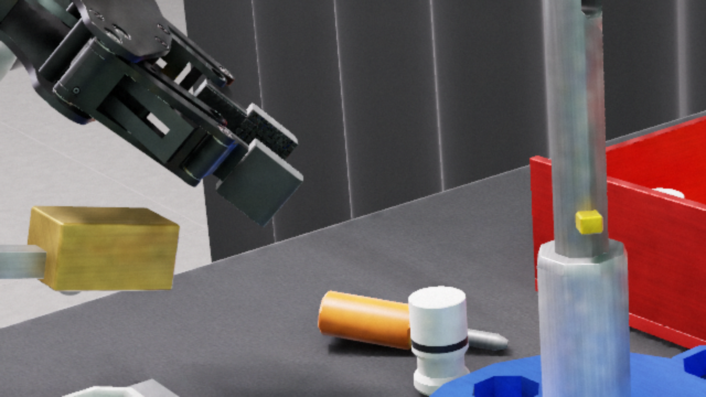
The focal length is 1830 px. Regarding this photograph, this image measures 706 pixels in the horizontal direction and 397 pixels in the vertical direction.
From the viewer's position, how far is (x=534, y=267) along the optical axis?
0.681 m

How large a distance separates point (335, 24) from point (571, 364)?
1.695 m

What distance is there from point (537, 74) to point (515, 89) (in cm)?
3.5

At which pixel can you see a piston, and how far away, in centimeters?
(440, 343), 57.1 centimeters

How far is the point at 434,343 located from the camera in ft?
1.874

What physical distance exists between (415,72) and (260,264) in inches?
55.34

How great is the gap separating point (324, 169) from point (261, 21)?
0.662ft

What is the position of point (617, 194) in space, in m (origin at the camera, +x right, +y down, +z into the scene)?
(0.087, -0.001, 0.606)

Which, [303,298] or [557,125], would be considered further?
[303,298]

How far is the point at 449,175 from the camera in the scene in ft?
6.574

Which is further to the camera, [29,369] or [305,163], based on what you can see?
[305,163]

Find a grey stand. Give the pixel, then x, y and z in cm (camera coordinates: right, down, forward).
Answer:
(125,263), at (-6.5, 1.8, 52.3)

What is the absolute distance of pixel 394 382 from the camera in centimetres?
59.3

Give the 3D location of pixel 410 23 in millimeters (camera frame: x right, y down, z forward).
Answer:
(66, -198, 2079)

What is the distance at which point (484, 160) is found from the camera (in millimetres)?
1973

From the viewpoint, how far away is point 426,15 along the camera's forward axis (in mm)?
2059

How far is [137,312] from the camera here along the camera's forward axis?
66.7 centimetres

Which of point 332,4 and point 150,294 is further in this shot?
point 332,4

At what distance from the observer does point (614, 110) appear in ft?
5.829
